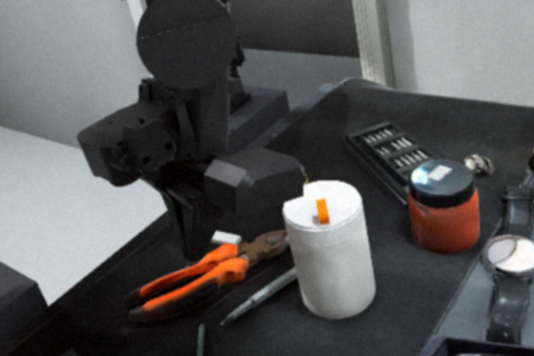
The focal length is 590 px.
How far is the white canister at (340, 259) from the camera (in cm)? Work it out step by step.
True size ~ 6.2 cm
Endpoints: (295, 267), (370, 255)
Size in pixels = sqrt((370 - 295)**2 + (267 - 255)**2) = 76 px
Distance from the camera = focal length * true size / size in pixels = 590 * 6.2 / 76 = 48.1 cm
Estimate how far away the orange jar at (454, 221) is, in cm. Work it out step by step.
True size ~ 6.0 cm
Endpoints: (411, 223), (479, 220)
Size in pixels = sqrt((479 - 411)**2 + (223 - 220)**2) = 68 px
Distance from the camera = focal length * true size / size in pixels = 590 * 6.0 / 68 = 52.1 cm
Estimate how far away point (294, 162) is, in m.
0.40
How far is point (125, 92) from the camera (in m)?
2.31
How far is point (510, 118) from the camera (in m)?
0.72
